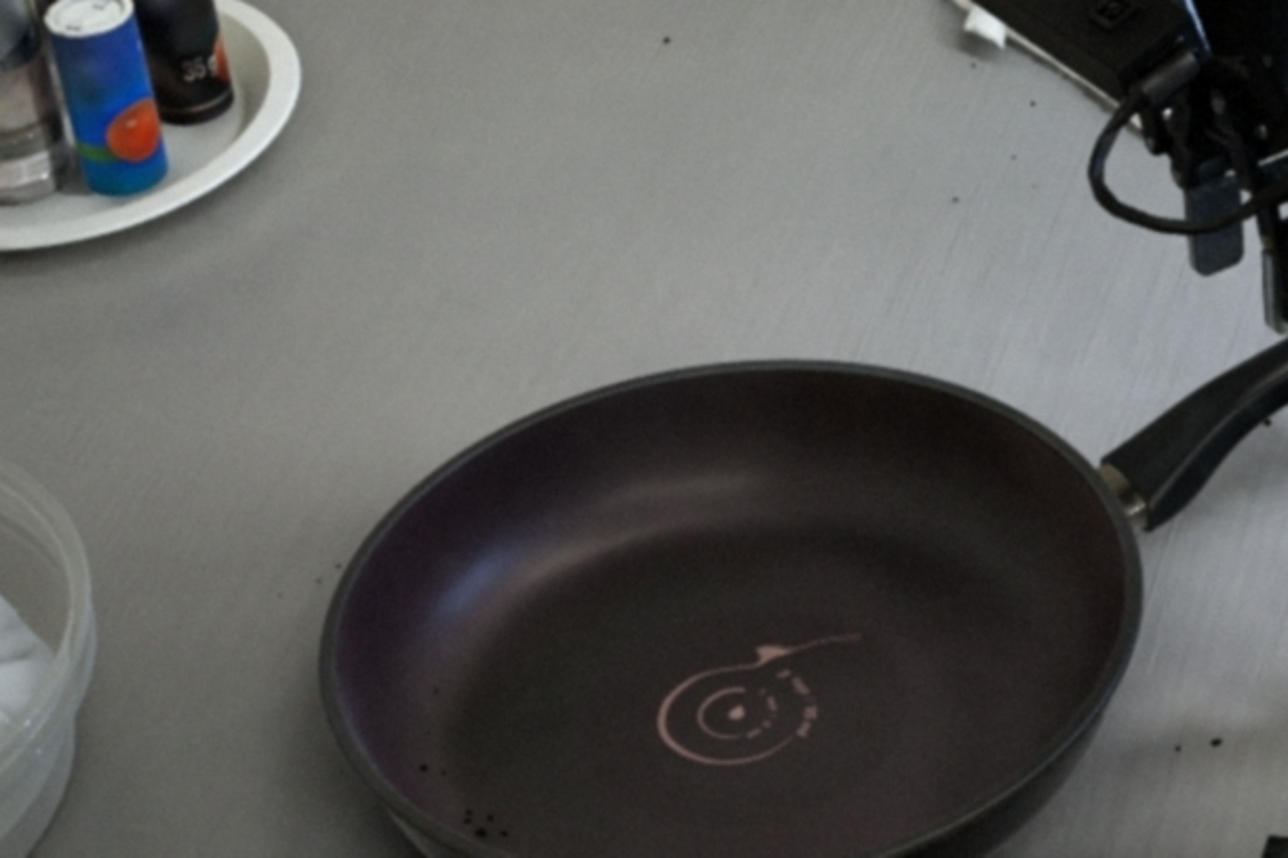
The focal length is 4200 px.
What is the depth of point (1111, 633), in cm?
159.4
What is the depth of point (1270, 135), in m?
1.534
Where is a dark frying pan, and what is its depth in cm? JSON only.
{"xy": [732, 627], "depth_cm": 166.1}
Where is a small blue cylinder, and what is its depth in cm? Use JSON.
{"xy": [100, 53], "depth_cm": 191.7}
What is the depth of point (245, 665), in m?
1.674
